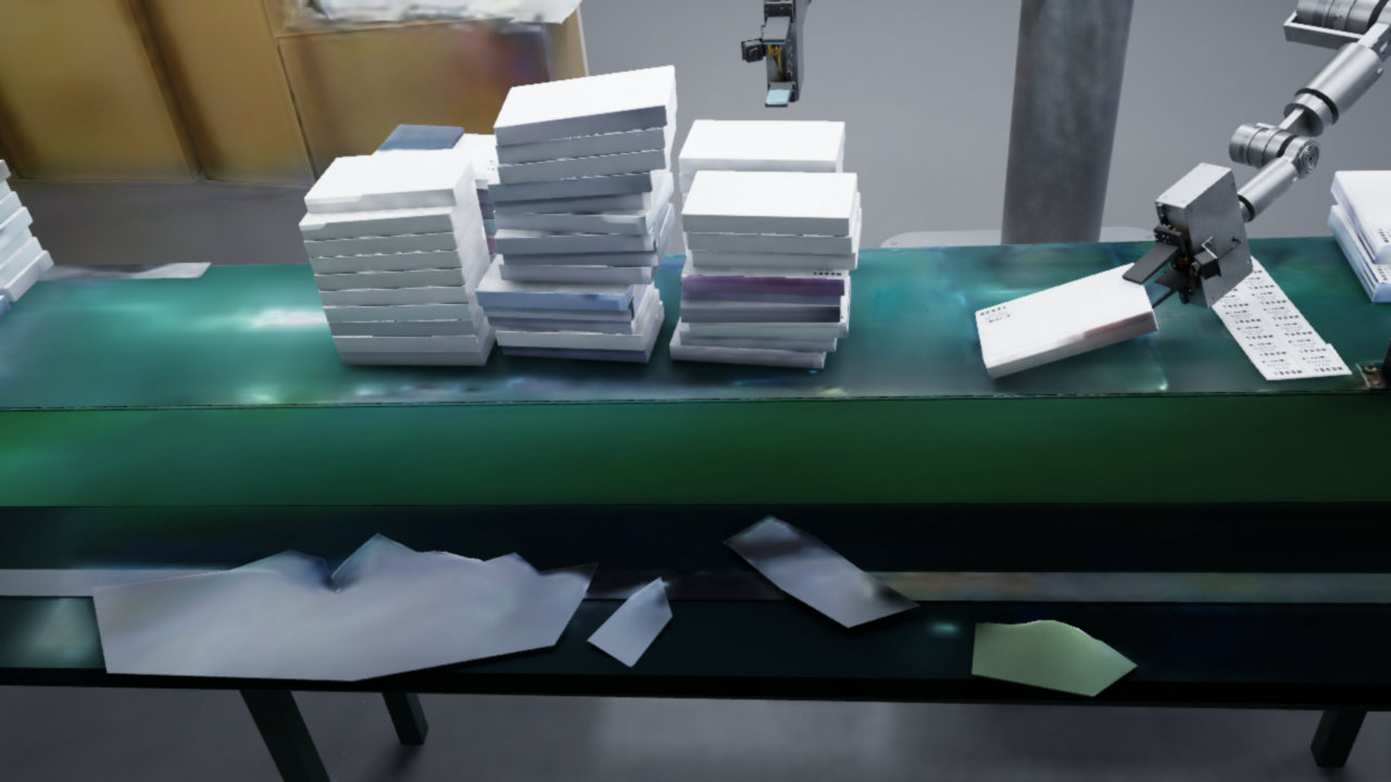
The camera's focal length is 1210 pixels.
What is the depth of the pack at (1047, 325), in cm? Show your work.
Actual span ≈ 19.6 cm
Opposite edges: (981, 345), (1147, 296)
Span in the image = √((1147 − 981)² + (345 − 296)²) = 173 px
Distance from the camera = focal length × actual span ÷ span in the image = 1210 × 19.6 ÷ 173 = 137.1 cm
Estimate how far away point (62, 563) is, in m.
1.35
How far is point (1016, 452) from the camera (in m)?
1.37
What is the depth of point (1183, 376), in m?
1.45
